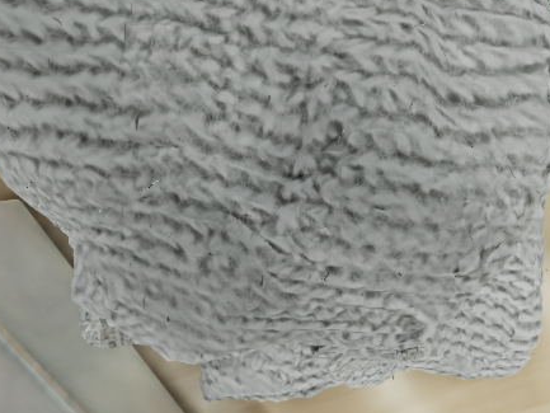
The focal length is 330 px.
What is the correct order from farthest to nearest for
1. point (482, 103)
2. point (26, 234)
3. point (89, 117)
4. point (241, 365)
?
point (26, 234) → point (241, 365) → point (89, 117) → point (482, 103)

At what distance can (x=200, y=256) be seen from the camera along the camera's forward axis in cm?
8.3

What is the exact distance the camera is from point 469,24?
58mm

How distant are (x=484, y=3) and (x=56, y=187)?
0.334 ft

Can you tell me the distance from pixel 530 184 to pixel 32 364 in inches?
6.58

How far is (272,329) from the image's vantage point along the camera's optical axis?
3.45 inches

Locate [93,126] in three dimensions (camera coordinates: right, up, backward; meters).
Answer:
(-0.035, 0.017, -0.078)

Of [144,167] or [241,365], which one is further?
[241,365]

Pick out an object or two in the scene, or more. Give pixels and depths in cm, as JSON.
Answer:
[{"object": "grey cloth", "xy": [400, 118], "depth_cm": 6.1}]

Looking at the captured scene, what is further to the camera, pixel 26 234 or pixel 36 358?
pixel 26 234

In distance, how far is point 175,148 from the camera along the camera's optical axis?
77 millimetres

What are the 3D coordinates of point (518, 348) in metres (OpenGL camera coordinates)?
(0.095, -0.055, -0.115)

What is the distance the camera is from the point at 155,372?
190 millimetres

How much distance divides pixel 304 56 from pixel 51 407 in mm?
146

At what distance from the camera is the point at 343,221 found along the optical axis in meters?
0.066

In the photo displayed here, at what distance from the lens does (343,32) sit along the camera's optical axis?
6.5cm

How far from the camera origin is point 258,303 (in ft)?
0.271
